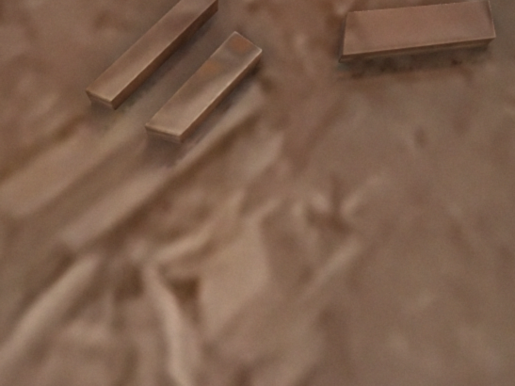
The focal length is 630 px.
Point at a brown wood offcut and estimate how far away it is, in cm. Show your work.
Pixel: (474, 28)
Edge pixels: (340, 38), (493, 21)
Size in the image = √((493 - 340)² + (38 - 21)²) = 154 px
Real size ≈ 5.2 cm
Depth = focal length × real size / size in the image = 630 × 5.2 / 154 = 21.3 cm
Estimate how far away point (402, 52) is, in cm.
20.4
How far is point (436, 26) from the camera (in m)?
0.205
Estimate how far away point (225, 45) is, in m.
0.189
